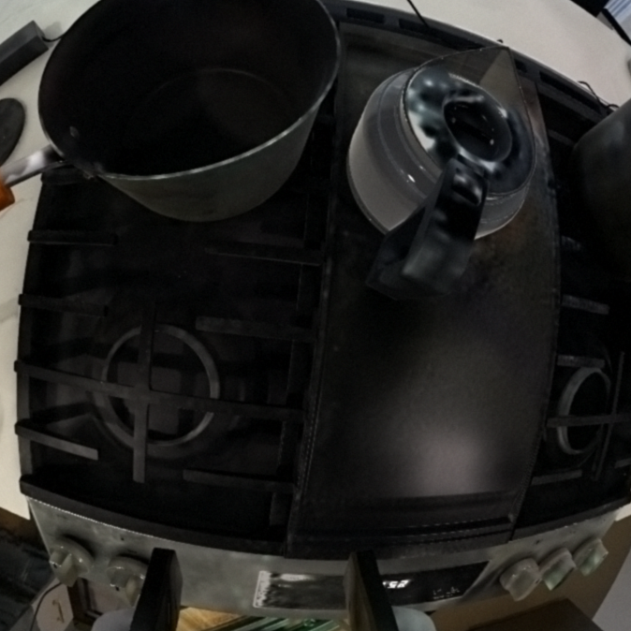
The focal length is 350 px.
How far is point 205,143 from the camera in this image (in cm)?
24.0

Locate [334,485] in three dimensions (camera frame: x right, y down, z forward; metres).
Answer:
(0.019, 0.134, 0.256)

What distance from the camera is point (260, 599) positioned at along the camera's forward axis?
0.281m

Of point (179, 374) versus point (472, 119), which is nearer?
point (472, 119)

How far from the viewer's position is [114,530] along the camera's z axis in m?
0.244

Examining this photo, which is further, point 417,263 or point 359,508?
point 359,508

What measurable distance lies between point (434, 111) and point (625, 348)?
44.0 cm

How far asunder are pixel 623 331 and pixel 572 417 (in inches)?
7.84

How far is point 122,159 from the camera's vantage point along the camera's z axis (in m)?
0.227

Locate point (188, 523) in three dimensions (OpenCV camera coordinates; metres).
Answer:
(-0.107, 0.188, 0.261)

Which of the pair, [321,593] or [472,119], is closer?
[472,119]

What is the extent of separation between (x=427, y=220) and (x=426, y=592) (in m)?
0.390

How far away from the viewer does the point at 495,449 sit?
0.901ft

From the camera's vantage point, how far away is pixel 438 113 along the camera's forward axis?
0.167m

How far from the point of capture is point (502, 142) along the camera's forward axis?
0.182 m

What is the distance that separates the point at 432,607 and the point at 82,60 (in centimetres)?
62.7

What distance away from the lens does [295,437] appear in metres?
0.267

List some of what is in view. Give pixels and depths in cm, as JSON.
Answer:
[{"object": "range knob", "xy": [528, 577], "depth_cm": 28.3}, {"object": "black power adapter", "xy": [14, 55], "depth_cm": 21.9}, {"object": "glass coffee carafe", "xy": [414, 178], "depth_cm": 18.5}, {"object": "gas stovetop", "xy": [24, 353], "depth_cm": 23.1}, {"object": "saucepan", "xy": [249, 62], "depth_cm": 23.0}]
